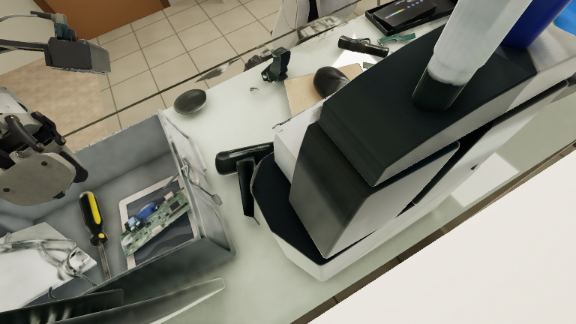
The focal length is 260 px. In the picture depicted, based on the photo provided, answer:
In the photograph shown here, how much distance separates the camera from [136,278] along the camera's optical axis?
0.298m

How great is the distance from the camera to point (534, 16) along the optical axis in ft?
0.389

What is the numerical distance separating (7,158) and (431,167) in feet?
1.139

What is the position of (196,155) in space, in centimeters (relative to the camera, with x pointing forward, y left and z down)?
(46.6, 16.3, -1.1)

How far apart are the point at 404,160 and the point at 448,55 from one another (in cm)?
4.9

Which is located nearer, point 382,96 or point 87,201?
point 382,96

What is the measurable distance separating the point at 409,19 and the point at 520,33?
20.35 inches

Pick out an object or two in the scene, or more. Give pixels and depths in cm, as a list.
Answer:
- black watch [278, 55]: 49.0 cm
- white marker [433, 89]: 11.4 cm
- black rectangular box [405, 10]: 57.7 cm

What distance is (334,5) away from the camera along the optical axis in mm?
788

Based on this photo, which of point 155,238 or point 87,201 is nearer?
point 155,238

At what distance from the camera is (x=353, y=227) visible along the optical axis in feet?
0.569

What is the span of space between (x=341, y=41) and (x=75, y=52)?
45.6cm

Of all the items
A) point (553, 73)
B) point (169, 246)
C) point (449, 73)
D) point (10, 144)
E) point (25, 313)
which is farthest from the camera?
point (169, 246)

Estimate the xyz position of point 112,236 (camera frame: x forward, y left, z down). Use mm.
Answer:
(410, 275, 117)

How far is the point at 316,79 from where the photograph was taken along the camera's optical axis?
48.6 cm

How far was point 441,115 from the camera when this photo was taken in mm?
122

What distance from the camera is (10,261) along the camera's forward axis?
348mm

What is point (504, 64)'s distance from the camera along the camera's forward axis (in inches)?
5.04
